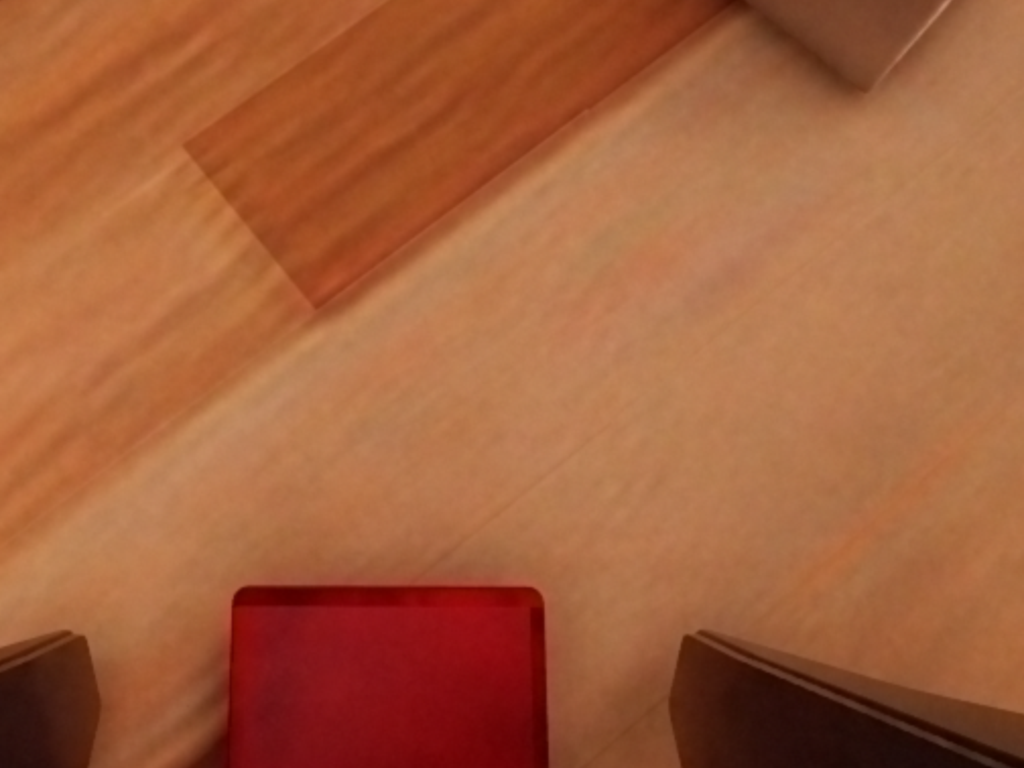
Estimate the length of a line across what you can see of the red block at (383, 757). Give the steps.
Real size ~ 2.9 cm
Edge pixels: (227, 757), (548, 757)
Size in the image = 548 - 227 = 321 px
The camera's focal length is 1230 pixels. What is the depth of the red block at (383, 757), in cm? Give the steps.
Distance = focal length * real size / size in the image = 1230 * 2.9 / 321 = 11.1 cm
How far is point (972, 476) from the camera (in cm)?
14.7
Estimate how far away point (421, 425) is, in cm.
14.7
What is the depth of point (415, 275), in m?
0.152
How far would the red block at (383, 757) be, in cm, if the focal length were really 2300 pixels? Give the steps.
Distance = focal length * real size / size in the image = 2300 * 2.9 / 321 = 20.8 cm
